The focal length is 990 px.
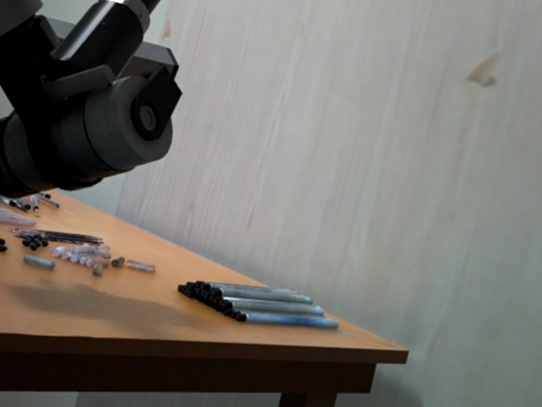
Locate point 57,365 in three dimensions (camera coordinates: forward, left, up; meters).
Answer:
(0.933, 0.198, -0.150)

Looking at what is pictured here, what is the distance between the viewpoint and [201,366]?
102.8 cm

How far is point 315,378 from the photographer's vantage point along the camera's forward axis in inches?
44.17

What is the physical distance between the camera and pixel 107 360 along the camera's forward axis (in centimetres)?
96.2

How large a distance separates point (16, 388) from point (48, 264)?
28.4 cm

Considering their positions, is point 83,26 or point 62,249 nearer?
point 83,26

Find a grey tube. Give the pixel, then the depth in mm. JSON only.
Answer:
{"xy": [288, 309], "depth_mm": 1181}

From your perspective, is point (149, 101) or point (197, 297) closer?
point (149, 101)

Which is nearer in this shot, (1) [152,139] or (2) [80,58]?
(1) [152,139]

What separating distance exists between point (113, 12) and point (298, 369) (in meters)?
0.462

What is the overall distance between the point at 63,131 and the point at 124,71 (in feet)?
1.277

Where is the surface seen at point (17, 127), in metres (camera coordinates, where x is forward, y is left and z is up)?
(0.703, 0.177, 0.053)

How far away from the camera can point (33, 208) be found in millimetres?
1617

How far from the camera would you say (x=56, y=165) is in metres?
0.686

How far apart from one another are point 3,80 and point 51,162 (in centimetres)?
6.2

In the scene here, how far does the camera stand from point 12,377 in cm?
90.9

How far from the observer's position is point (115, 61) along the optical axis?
32.45 inches

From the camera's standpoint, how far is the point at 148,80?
2.266 feet
